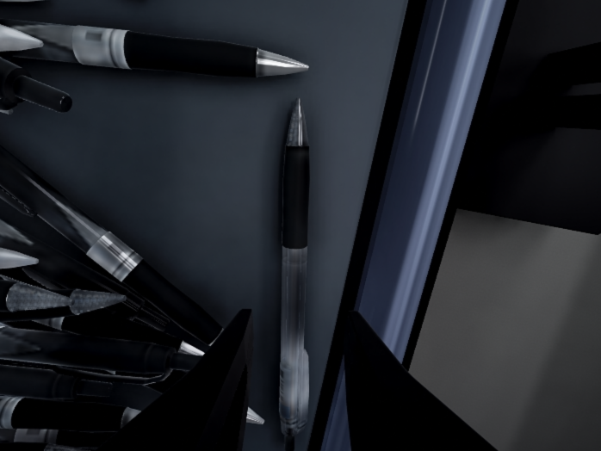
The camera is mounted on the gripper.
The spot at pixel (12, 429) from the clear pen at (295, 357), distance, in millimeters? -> 113 mm
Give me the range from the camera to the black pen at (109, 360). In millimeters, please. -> 126 mm
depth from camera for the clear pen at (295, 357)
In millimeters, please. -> 150 mm
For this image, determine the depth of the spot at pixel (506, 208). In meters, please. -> 0.977 m
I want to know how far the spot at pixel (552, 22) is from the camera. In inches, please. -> 34.0 in
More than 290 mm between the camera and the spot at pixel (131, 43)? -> nope
